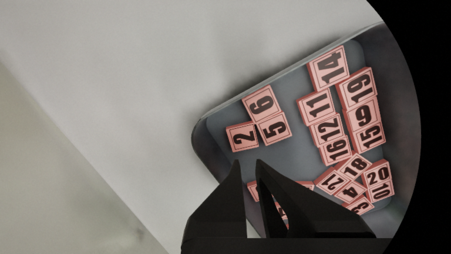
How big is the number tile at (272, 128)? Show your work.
Actual size ≈ 3.0 cm
Endpoints: (260, 134), (287, 122)
Size in the image = √((287 − 260)² + (134 − 122)²) = 30 px
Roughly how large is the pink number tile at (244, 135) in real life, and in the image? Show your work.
Actual size ≈ 3.0 cm
Endpoints: (229, 140), (255, 133)
Size in the image = √((255 − 229)² + (140 − 133)²) = 27 px
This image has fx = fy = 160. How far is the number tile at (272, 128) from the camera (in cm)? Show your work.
Distance from the camera = focal length × actual size ÷ size in the image = 160 × 3.0 ÷ 30 = 16.0 cm
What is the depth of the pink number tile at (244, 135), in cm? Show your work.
Distance from the camera = focal length × actual size ÷ size in the image = 160 × 3.0 ÷ 27 = 17.8 cm
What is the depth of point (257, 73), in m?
0.160
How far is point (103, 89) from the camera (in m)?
0.167
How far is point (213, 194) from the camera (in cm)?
7.0
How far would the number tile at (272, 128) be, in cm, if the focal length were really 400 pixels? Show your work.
Distance from the camera = focal length × actual size ÷ size in the image = 400 × 3.0 ÷ 30 = 40.0 cm
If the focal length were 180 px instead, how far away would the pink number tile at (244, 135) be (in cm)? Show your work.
Distance from the camera = focal length × actual size ÷ size in the image = 180 × 3.0 ÷ 27 = 20.0 cm
